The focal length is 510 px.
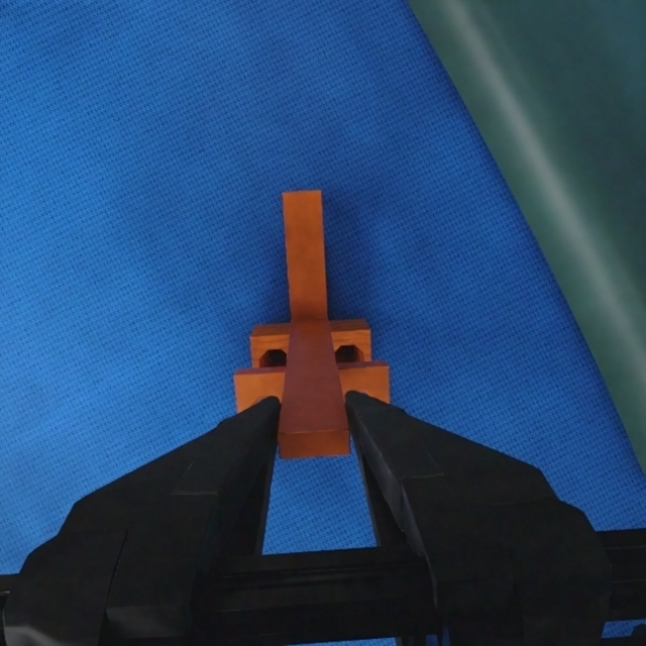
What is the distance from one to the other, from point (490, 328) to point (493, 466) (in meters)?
0.222

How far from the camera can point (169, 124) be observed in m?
0.301

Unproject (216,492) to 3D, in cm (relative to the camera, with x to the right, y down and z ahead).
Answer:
(-1.9, 2.9, 8.9)

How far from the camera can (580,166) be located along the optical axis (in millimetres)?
272

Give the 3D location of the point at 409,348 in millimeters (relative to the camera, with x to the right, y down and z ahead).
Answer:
(51, 15, 301)

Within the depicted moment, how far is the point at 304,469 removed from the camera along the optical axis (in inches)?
11.80

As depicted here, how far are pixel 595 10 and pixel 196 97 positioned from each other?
0.209m

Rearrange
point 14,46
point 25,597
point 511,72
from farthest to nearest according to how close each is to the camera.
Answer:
point 14,46 → point 511,72 → point 25,597

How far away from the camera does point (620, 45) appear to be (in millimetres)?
223

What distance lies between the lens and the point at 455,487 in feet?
0.285

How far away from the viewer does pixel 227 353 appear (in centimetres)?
30.0

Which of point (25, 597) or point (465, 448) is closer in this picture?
point (25, 597)

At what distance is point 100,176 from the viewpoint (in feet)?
0.986

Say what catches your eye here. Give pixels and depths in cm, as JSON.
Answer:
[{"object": "orange bracket", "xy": [315, 355], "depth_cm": 20.9}]

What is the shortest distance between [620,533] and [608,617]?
0.014 m

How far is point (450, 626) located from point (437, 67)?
12.06 inches

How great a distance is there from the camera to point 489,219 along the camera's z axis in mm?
303

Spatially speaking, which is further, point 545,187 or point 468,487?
point 545,187
